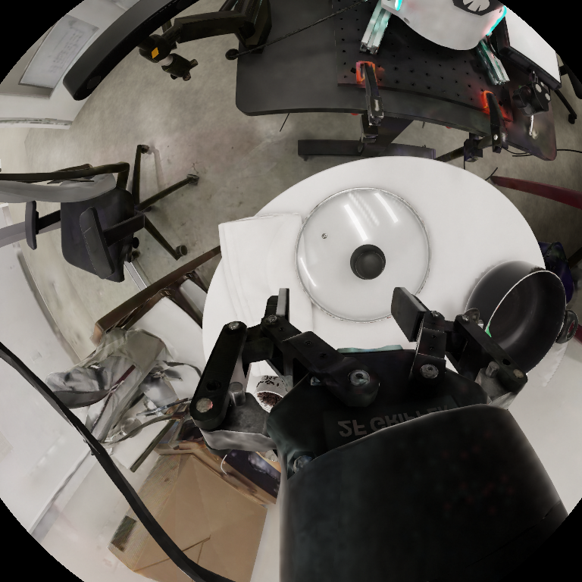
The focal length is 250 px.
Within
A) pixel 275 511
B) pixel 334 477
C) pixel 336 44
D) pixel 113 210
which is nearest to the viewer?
pixel 334 477

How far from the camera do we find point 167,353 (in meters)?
0.789

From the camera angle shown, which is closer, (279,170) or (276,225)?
(276,225)

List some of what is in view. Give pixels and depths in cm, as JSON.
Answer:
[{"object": "bag", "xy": [102, 391], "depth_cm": 53.1}, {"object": "office chair", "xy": [86, 241], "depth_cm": 59.0}, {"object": "glass lid", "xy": [349, 276], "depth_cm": 40.3}]

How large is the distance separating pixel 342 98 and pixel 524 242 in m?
0.452

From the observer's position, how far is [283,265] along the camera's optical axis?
0.440 meters

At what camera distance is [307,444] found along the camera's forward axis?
60 millimetres

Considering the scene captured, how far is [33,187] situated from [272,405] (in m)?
0.941

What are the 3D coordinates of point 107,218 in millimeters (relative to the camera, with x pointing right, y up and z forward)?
(-710, 281, 741)

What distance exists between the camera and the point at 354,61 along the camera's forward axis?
240mm

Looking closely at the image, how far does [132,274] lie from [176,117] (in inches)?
38.98

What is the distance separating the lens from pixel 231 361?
91 mm

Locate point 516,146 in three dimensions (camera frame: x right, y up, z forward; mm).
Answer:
(392, 251, 244)

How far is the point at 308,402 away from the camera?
2.95 inches

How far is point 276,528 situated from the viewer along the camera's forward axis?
776 millimetres

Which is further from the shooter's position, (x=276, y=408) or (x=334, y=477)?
(x=276, y=408)

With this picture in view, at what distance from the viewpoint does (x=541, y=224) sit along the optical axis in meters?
0.874

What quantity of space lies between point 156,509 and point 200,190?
141.0 cm
